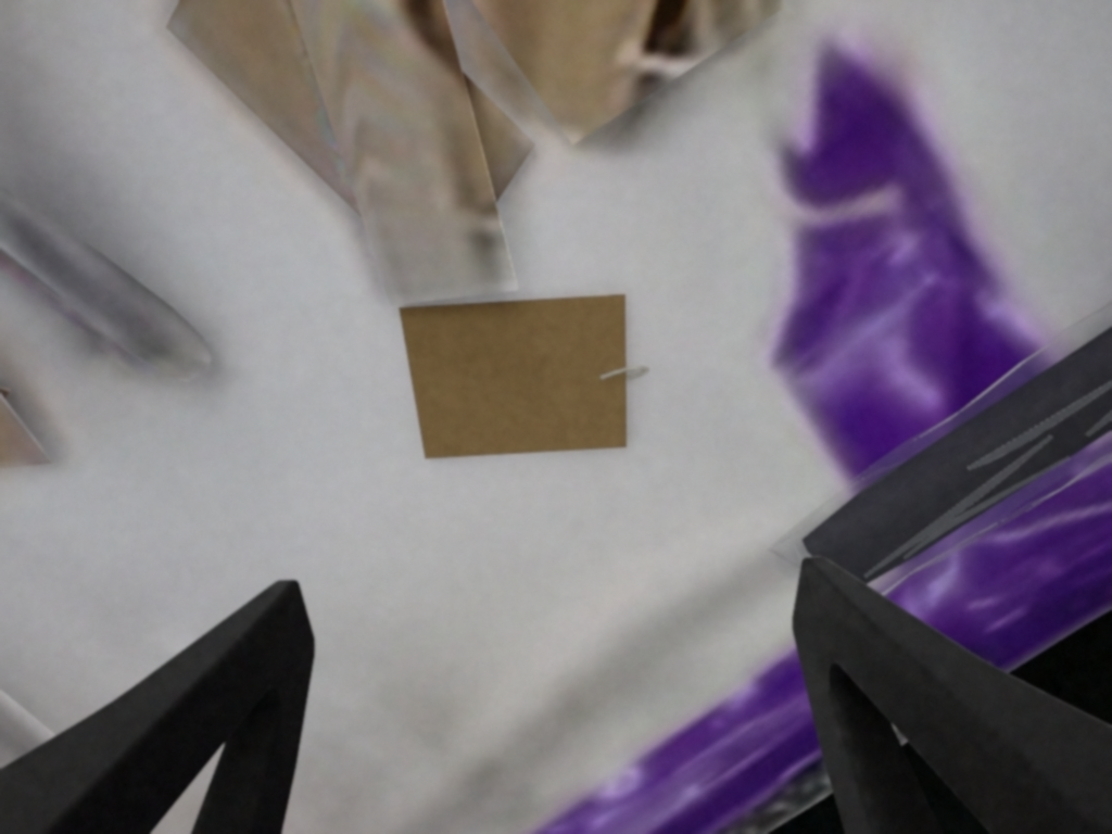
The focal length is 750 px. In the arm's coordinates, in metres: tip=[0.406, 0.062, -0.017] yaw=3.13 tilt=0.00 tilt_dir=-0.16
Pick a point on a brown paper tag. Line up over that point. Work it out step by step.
Brown paper tag: pixel (465, 406)
Spot straight below the gripper: (546, 371)
Gap right in the image ≈ -0.020 m
Gap up in the image ≈ -0.008 m
Image right, in the arm's axes = (cos(yaw), sin(yaw)) = (cos(3.13), sin(3.13)) = (-1.000, 0.012)
Image up, in the arm's axes = (-sin(yaw), cos(yaw)) = (-0.012, -1.000)
Move = gap right · image right + gap up · image up = -0.020 · (-1.000, 0.012) + (-0.008) · (-0.012, -1.000) = (0.020, 0.008) m
Goal = tip + move = (0.406, 0.062) + (0.020, 0.008) = (0.426, 0.070) m
Distance to move = √(0.020² + 0.008²) = 0.022 m
Lined up already (within 0.02 m)? 0.022 ≥ 0.02, so no
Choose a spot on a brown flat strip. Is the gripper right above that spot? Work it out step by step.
Brown flat strip: pixel (395, 88)
Spot straight below the gripper: (546, 371)
Gap right in the image ≈ -0.026 m
Gap up in the image ≈ 0.063 m
Image right, in the arm's axes = (cos(yaw), sin(yaw)) = (cos(3.13), sin(3.13)) = (-1.000, 0.012)
Image up, in the arm's axes = (-sin(yaw), cos(yaw)) = (-0.012, -1.000)
Move = gap right · image right + gap up · image up = -0.026 · (-1.000, 0.012) + 0.063 · (-0.012, -1.000) = (0.025, -0.063) m
Goal = tip + move = (0.406, 0.062) + (0.025, -0.063) = (0.431, -0.001) m
Distance to move = √(0.025² + (-0.063)²) = 0.068 m
Lined up (within 0.02 m)? 0.068 ≥ 0.02, so no
